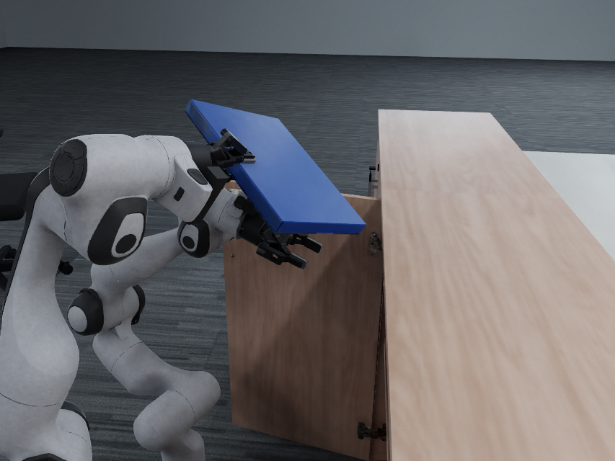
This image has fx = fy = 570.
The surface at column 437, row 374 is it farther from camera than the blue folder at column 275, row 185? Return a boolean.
false
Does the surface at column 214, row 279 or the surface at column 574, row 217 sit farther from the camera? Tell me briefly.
the surface at column 214, row 279
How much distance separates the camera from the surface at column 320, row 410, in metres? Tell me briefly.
Close to 1.68 m.
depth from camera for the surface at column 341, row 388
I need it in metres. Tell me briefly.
Looks like 1.62 m.
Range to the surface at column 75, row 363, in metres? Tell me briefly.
0.83 m.
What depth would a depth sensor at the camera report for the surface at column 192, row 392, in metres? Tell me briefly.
1.45 m, roughly.
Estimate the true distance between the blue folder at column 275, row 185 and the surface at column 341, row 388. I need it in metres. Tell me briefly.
Roughly 0.86 m.
